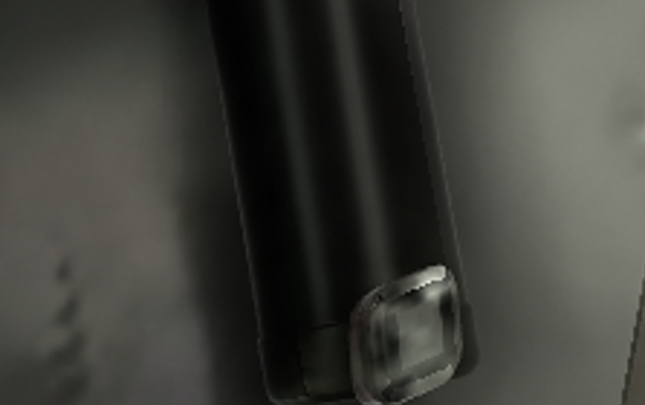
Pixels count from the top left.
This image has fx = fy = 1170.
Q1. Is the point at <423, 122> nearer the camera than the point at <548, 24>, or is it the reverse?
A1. point at <423, 122>

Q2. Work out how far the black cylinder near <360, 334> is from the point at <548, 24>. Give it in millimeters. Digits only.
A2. 93

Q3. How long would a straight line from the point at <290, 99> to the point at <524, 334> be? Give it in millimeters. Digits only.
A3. 74

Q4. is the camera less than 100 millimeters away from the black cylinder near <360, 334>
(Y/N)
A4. N

